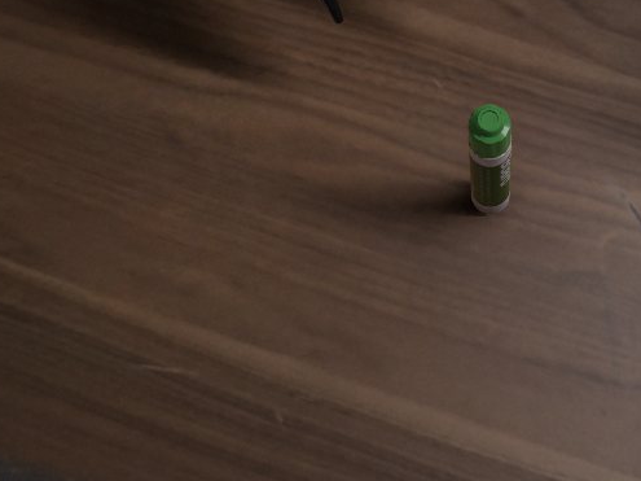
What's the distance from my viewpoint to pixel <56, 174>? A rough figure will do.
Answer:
93 cm.
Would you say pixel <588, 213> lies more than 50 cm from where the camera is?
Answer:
Yep.
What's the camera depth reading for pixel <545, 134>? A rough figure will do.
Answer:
92 cm.
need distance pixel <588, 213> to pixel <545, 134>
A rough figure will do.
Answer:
4 cm.
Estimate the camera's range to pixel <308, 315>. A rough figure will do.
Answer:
91 cm.
